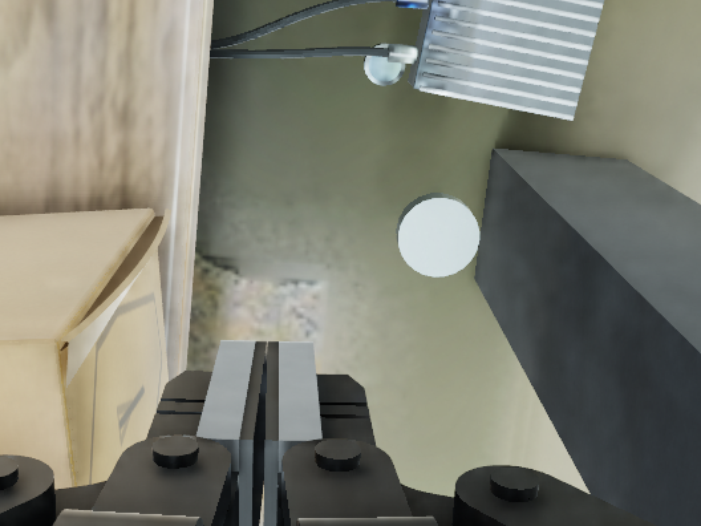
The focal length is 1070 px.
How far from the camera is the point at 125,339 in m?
0.186

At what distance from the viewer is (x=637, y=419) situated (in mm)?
604

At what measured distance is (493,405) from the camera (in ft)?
3.878

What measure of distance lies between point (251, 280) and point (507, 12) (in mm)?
501

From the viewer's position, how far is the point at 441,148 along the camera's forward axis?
1102mm

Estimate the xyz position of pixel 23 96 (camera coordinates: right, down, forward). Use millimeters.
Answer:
(-68, -34, 219)

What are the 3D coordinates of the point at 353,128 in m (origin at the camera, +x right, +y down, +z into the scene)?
(0.003, -0.137, 1.093)

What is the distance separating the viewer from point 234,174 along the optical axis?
1100mm

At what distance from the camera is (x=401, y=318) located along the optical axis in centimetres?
115.0

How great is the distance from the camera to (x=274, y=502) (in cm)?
12.4

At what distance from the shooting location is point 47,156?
0.223 metres

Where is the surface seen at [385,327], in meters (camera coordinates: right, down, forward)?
(0.037, 0.070, 1.152)

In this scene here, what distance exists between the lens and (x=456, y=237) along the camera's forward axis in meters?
0.786
